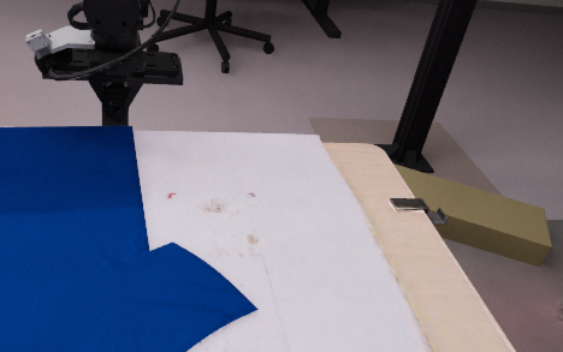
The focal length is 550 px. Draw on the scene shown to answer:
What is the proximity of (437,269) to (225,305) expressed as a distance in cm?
26.4

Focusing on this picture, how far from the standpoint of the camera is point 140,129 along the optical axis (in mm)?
1990

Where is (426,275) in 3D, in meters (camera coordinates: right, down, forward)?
(0.160, 0.111, 0.628)

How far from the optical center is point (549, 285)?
1.674 meters

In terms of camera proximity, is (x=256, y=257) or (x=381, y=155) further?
(x=381, y=155)

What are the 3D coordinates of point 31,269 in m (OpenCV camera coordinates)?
(-0.234, 0.088, 0.500)

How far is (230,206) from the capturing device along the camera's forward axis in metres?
0.637

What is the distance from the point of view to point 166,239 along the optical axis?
572mm

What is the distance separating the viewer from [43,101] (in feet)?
6.675

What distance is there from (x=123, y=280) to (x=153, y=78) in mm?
411

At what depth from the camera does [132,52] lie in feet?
1.963

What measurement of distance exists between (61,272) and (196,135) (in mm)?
300

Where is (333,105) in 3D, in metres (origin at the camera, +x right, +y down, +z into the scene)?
(0.223, -0.313, 2.413)

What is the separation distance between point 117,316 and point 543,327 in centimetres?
137.7

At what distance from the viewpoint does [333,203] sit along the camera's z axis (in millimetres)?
675

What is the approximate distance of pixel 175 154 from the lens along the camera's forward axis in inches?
27.70

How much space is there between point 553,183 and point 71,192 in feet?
6.648

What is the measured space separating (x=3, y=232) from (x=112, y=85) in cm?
23.0

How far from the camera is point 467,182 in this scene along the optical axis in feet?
6.779
